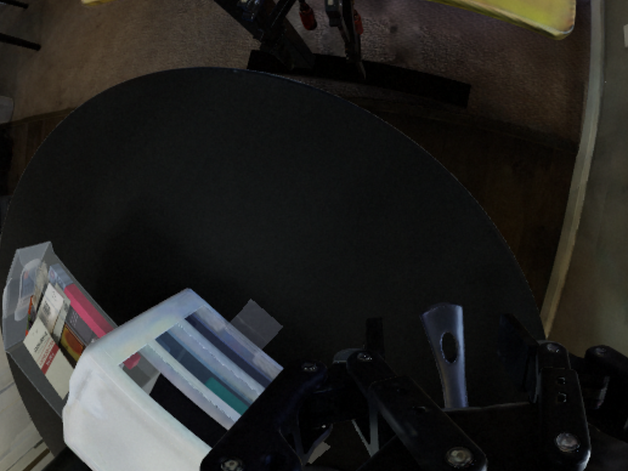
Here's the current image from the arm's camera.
If the gripper moves 50 mm in the direction it points, is it still short of the frying pan at (453, 387), or not? Return a boolean.
true

Quick one: lateral offset from the jaws to the spot at (379, 253)? In millimetres, please. Leave out the unit. Count right as positive.
-29

sideways offset the frying pan at (453, 387) vs gripper
In millimetres, please. Leave out the unit. Positive means right.
36

